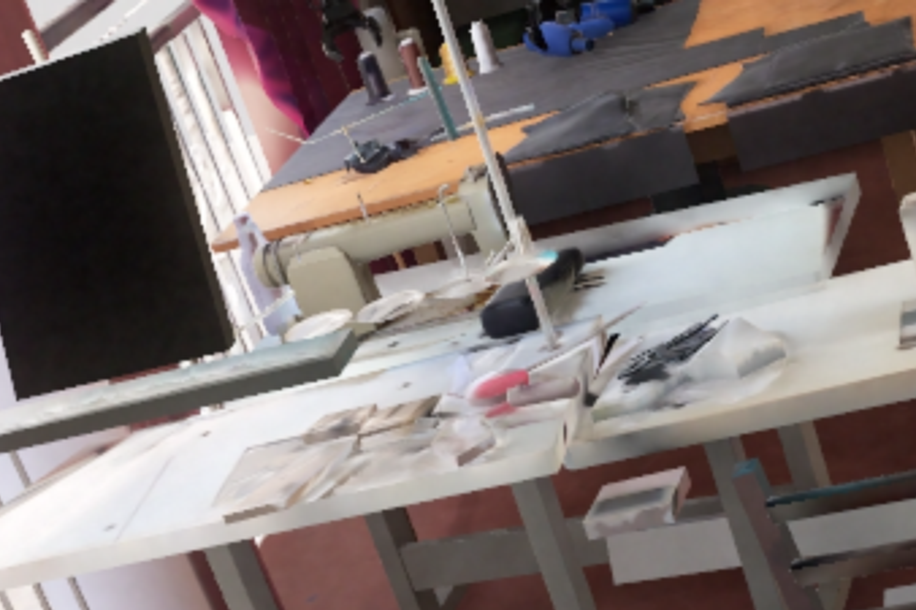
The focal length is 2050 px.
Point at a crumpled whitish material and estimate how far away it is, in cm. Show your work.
Pixel: (659, 378)
Opposite edges: (590, 416), (768, 333)
Size in the image = sqrt((768 - 590)^2 + (416 - 333)^2) = 196 px
Real size ≈ 31.0 cm
Distance = focal length * real size / size in the image = 2050 * 31.0 / 196 = 324.2 cm
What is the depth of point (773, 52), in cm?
413.7
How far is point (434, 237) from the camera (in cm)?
383.5
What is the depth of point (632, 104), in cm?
414.7
